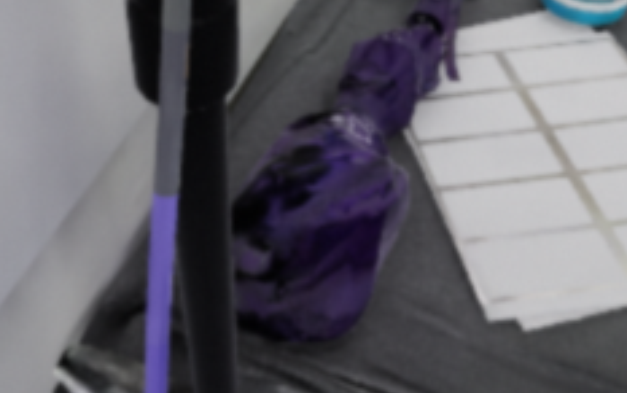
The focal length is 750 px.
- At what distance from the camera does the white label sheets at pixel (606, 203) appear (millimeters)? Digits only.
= 581
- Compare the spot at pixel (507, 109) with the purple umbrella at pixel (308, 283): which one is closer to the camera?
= purple umbrella at pixel (308, 283)
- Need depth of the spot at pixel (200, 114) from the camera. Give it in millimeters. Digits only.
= 284
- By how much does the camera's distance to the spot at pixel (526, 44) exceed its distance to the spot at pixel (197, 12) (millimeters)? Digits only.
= 463
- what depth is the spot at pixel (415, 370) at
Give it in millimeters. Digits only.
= 493
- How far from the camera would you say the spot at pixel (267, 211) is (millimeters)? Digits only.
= 469
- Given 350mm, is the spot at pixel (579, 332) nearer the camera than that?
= No.
